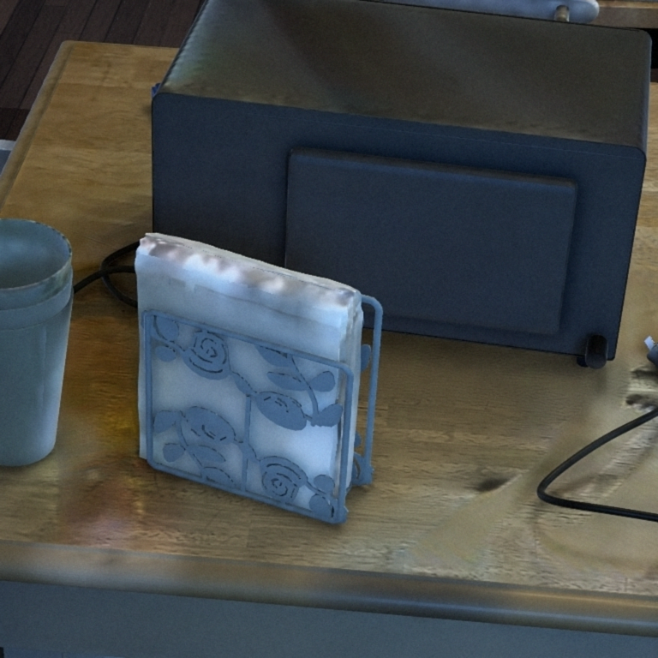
the surface at x=50, y=212 / the cup seen at x=17, y=321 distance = 0.39 m
the cup seen at x=17, y=321 observed depth = 1.20 m
measured depth of the power cord seen at x=86, y=280 = 1.47 m
the surface at x=50, y=212 distance from viewpoint = 1.58 m
